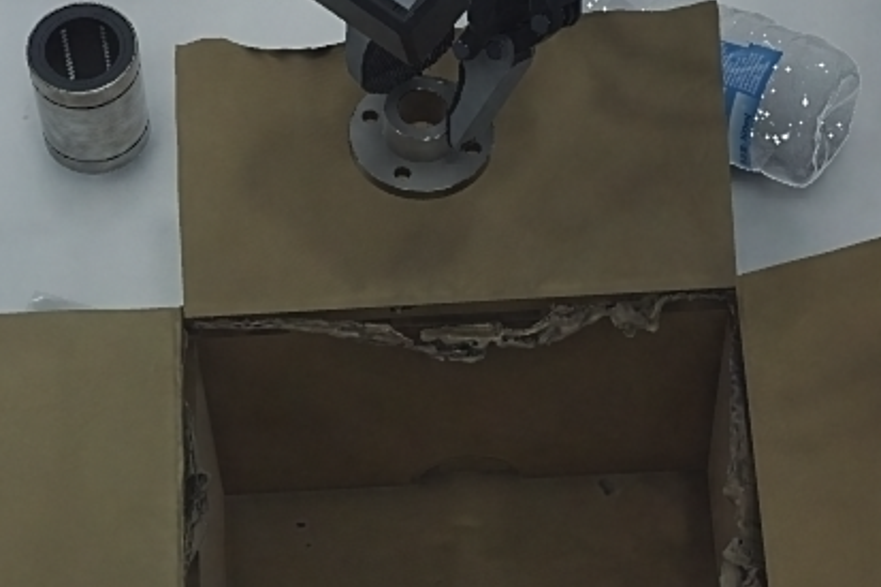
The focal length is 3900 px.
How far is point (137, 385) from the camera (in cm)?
158.4
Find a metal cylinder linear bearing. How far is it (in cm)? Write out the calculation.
Pixel: (69, 56)
Endpoints: (72, 2), (107, 172)
Size in pixels = sqrt((107 - 72)^2 + (172 - 2)^2) = 174 px
Actual size: about 8.5 cm
Depth = focal length * actual size / size in pixels = 3900 * 8.5 / 174 = 190.5 cm
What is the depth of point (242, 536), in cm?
172.3
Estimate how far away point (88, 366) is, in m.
1.589
